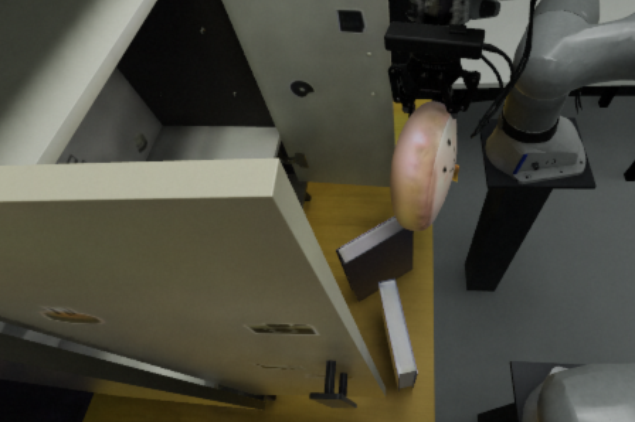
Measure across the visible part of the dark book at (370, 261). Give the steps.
True span: about 16.7 cm
Edge pixels: (346, 276), (413, 237)
Span in pixels = sqrt((413 - 346)^2 + (276 - 237)^2) = 78 px
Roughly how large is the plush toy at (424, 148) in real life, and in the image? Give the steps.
True span: about 19.9 cm
Edge pixels: (424, 103), (424, 229)
Span in pixels = 229 - 103 = 126 px
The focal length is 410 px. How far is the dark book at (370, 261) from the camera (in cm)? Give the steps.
Depth = focal length * true span / span in pixels = 410 * 16.7 / 78 = 87.8 cm
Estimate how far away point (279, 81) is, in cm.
75.6
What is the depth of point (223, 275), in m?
0.197
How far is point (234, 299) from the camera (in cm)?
23.2
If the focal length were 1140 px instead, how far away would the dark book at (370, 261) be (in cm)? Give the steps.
Depth = focal length * true span / span in pixels = 1140 * 16.7 / 78 = 244.1 cm
